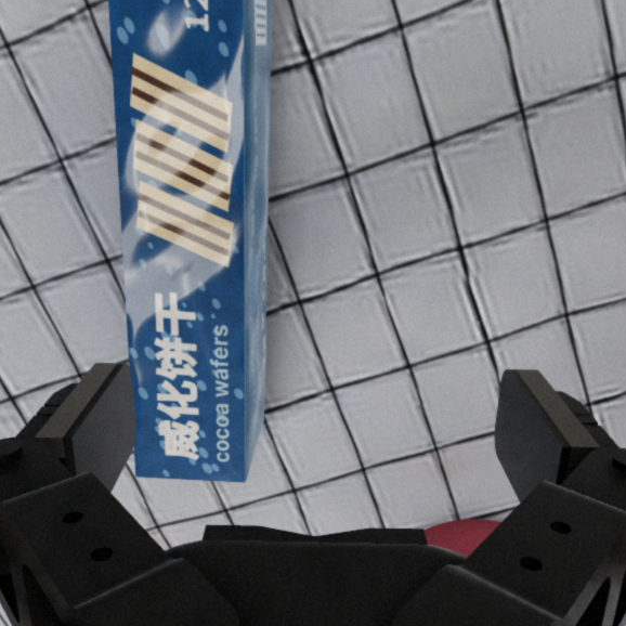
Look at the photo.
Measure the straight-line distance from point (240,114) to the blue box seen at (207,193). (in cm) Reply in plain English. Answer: The Euclidean distance from point (240,114) to the blue box seen at (207,193) measures 3.0 cm.
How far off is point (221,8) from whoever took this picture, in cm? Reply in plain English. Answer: Point (221,8) sits 21.7 cm from the camera.
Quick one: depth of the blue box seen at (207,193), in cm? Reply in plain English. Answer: The range from the camera to the blue box seen at (207,193) is 23.5 cm.
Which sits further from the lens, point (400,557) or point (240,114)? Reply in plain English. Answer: In terms of distance to the camera, between point (240,114) and point (400,557) the larger belongs to point (240,114).
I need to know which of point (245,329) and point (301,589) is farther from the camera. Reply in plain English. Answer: Out of point (245,329) and point (301,589), the one further from the camera is point (245,329).
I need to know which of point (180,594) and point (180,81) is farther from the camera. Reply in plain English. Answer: Measured from the camera, the farther of point (180,594) and point (180,81) is point (180,81).
